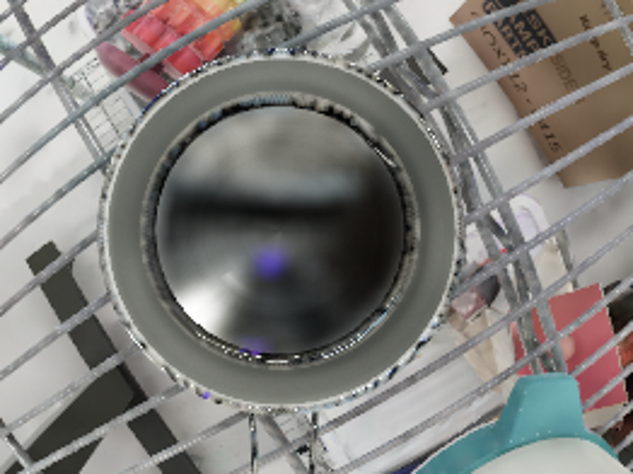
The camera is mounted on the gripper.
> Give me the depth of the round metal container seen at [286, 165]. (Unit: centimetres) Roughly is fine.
13 cm or so.
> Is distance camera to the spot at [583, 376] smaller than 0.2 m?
No.
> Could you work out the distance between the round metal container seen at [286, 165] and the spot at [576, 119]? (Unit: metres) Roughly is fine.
I get 0.85 m.
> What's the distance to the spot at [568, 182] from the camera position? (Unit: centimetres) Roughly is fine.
89 cm, roughly.
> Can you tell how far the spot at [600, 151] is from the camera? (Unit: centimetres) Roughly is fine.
I'd estimate 74 cm.
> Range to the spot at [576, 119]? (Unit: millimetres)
I'd estimate 749 mm.
